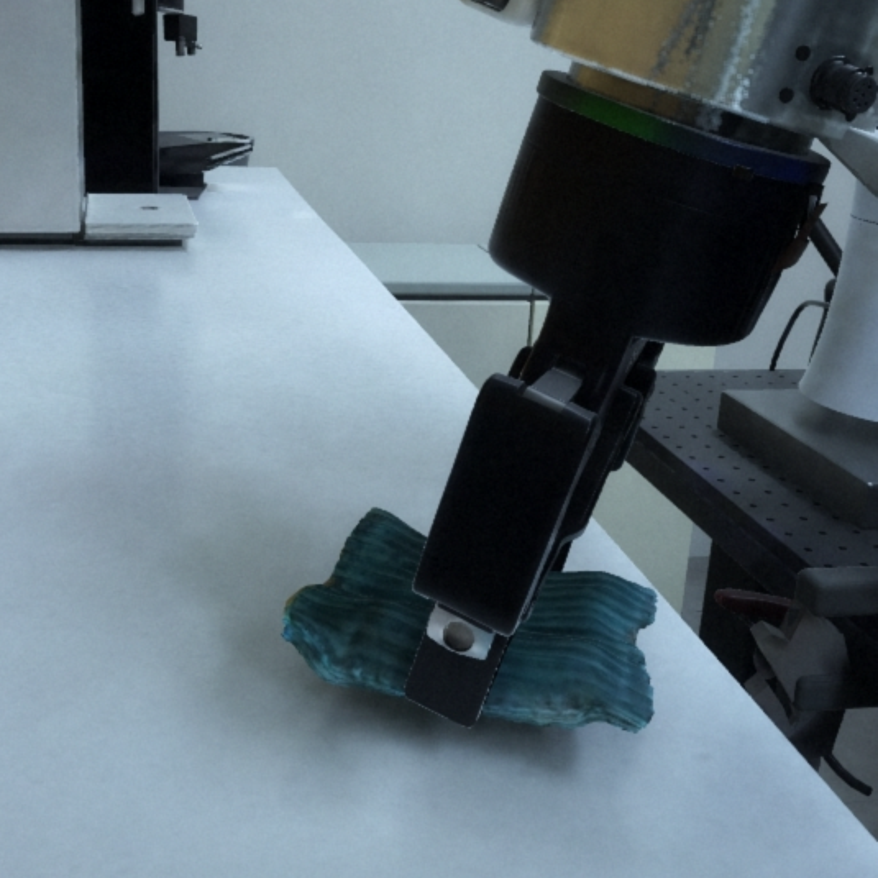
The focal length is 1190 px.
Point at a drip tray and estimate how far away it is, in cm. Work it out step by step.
Location: (156, 225)
Edge pixels: (83, 216), (193, 216)
Span in pixels = 193 - 83 = 110 px
Real span ≈ 9.8 cm
Distance from the camera = focal length × real span / span in pixels = 1190 × 9.8 / 110 = 106.0 cm
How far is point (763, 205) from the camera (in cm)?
28.0
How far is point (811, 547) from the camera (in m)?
0.786
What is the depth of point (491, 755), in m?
0.334
